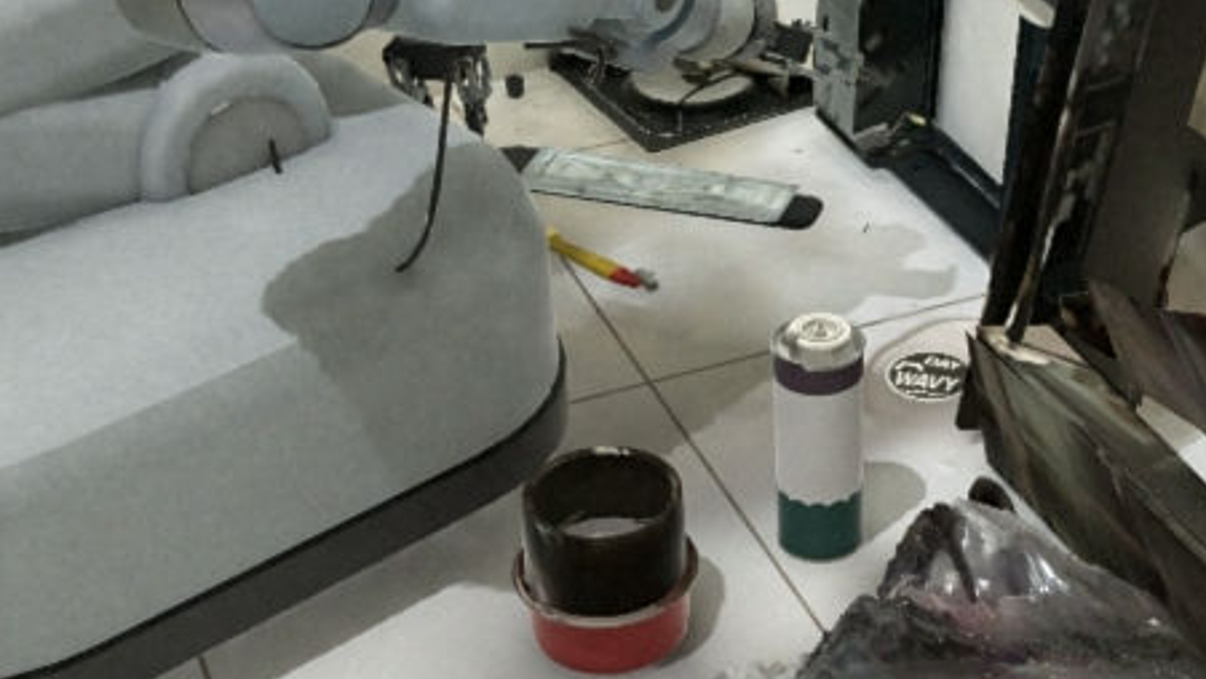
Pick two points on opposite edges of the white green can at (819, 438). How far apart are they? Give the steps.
Physical span ≈ 6.3 cm
Edge pixels: (776, 438), (863, 438)
Span in pixels = 863 - 776 = 87 px
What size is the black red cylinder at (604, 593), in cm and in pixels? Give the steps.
Physical span ≈ 16.4 cm
Edge pixels: (604, 446), (604, 675)
Span in pixels = 675 - 446 = 229 px
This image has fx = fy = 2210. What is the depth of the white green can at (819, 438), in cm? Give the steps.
Depth = focal length * physical span / span in pixels = 2210 * 6.3 / 87 = 160.0 cm
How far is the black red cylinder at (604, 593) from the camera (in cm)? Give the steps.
Depth = focal length * physical span / span in pixels = 2210 * 16.4 / 229 = 158.3 cm
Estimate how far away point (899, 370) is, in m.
1.862
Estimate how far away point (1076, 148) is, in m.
1.673
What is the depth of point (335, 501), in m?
1.514
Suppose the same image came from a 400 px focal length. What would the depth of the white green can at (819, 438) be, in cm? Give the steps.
Depth = focal length * physical span / span in pixels = 400 * 6.3 / 87 = 29.0 cm
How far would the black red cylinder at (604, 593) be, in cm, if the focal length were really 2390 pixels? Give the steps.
Depth = focal length * physical span / span in pixels = 2390 * 16.4 / 229 = 171.2 cm
